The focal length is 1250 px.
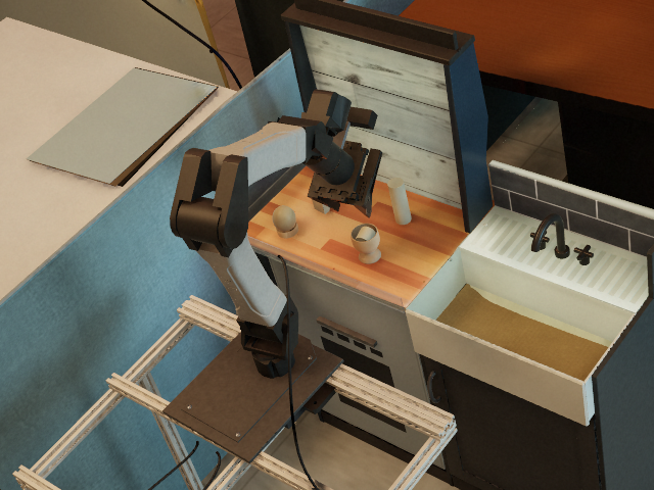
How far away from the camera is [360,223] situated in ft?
7.444

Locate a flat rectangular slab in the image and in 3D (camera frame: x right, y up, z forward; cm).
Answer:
[93,137], at (-43.5, 20.1, 232.1)

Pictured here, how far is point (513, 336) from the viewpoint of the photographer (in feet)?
6.961

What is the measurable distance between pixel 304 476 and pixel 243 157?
0.478 m

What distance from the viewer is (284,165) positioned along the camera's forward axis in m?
1.826

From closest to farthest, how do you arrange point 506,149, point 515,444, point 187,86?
point 515,444 → point 187,86 → point 506,149

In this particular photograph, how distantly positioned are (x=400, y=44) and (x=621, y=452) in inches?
30.84

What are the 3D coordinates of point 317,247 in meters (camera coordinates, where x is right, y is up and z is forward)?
(-0.018, -0.005, 2.245)

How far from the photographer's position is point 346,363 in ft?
7.867

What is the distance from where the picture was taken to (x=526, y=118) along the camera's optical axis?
3235 millimetres

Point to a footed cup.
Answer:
(367, 252)

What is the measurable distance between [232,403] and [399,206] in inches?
19.89

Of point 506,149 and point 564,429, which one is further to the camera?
point 506,149

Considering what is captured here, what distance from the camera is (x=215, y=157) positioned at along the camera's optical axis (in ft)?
5.641

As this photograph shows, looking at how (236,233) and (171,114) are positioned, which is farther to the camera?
(171,114)

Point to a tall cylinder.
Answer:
(401, 197)

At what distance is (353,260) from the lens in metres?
2.201

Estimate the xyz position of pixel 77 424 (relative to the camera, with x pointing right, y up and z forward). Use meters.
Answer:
(-0.401, -0.288, 2.000)

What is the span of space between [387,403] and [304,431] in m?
0.787

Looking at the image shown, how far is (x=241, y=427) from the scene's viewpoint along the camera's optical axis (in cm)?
188.7

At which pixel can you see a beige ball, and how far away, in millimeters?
(285, 221), 2249 millimeters
